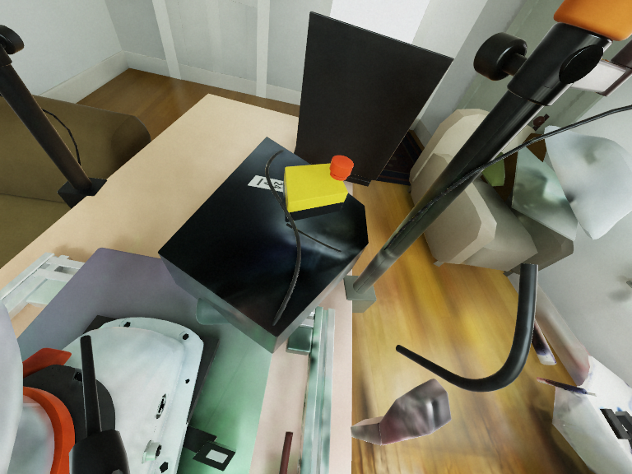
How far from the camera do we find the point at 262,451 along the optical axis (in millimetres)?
303

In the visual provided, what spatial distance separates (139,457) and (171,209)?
44.1cm

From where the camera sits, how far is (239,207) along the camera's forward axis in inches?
14.56

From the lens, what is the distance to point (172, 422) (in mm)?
261

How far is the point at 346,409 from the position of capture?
35.3cm

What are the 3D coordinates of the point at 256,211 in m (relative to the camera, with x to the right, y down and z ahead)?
(-0.100, -0.043, 0.374)

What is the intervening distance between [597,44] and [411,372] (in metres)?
1.283

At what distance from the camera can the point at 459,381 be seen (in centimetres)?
16.7

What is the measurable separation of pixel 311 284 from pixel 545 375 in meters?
1.756

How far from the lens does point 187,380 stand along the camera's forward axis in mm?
290

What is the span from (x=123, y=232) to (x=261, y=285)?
36.4 cm

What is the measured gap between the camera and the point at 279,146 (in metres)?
0.509

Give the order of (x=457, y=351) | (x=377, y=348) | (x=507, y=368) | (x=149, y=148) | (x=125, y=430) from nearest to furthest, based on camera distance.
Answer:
(x=507, y=368)
(x=125, y=430)
(x=149, y=148)
(x=377, y=348)
(x=457, y=351)

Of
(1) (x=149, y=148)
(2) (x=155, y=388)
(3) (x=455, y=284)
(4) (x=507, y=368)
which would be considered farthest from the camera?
(3) (x=455, y=284)

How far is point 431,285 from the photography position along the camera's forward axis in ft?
4.846

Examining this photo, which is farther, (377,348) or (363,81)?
(377,348)

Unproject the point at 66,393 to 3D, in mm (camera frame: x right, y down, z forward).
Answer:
(-186, 117, 167)

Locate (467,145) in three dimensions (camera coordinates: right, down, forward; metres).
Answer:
(0.157, -0.095, 0.231)

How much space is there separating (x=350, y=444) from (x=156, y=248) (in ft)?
1.575

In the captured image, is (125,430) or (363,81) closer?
(125,430)

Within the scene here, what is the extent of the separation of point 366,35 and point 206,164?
1.615ft

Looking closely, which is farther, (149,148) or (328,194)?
(149,148)

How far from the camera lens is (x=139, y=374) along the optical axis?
22.3 cm
